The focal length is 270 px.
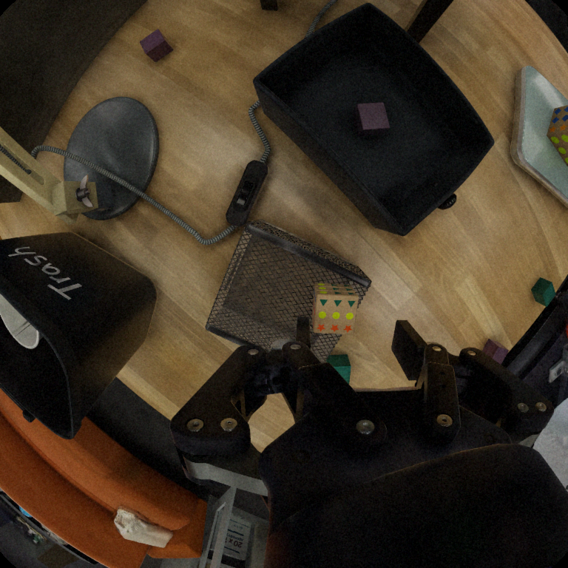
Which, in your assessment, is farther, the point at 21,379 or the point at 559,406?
the point at 559,406

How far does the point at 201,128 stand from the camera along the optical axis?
23.3 centimetres

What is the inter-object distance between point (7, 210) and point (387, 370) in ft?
2.056

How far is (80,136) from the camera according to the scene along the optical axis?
22.5 cm

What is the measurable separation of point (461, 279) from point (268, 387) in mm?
262

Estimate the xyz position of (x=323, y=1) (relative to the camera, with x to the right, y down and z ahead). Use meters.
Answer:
(0.044, -0.317, 0.179)

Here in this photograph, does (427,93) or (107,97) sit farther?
(107,97)

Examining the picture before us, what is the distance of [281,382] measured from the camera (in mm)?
117

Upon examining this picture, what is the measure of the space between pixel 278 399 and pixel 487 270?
302 millimetres

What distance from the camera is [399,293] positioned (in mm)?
271

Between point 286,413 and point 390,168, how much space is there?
0.310 metres

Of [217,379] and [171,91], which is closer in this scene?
[217,379]

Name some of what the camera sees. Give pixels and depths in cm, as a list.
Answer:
- lamp cord switch [247,183]: 22.5 cm
- small cube [328,317]: 18.5 cm
- kitchen scale [528,108]: 17.1 cm
- black trash bin [61,280]: 16.8 cm

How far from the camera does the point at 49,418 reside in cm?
15.5

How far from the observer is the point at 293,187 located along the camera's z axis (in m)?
0.247

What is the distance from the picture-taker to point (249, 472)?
6.2 centimetres

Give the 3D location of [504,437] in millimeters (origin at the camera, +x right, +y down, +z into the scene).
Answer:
(72, 50, 56)

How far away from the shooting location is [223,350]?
301 millimetres
